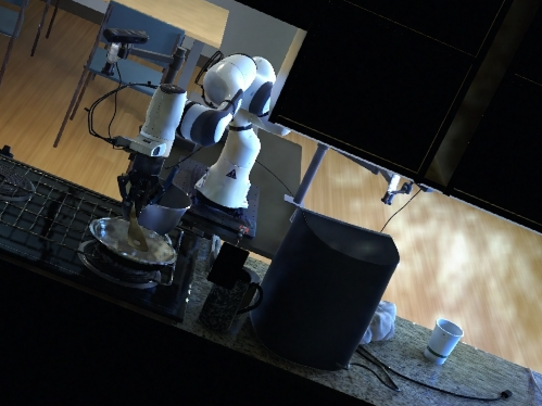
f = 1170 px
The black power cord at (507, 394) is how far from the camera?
roughly 3.35 m
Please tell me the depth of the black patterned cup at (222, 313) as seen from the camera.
roughly 2.97 m
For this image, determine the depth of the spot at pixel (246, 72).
roughly 3.26 m
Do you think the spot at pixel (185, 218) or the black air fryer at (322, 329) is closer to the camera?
the black air fryer at (322, 329)
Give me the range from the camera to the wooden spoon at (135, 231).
roughly 3.01 m
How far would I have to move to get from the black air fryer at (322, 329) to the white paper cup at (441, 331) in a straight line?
roughly 0.52 m
